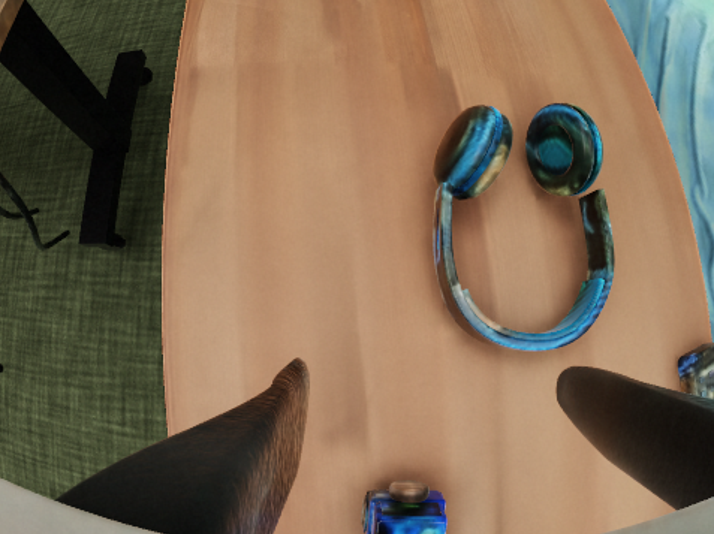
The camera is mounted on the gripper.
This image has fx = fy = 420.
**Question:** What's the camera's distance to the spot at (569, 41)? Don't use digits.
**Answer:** Thirty-three centimetres.

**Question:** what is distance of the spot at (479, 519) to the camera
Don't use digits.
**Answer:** Twenty-five centimetres.

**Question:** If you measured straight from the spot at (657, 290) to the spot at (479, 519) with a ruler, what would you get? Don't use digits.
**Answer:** Twenty-two centimetres.

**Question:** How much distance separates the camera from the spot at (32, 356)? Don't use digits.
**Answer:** Seventy centimetres.

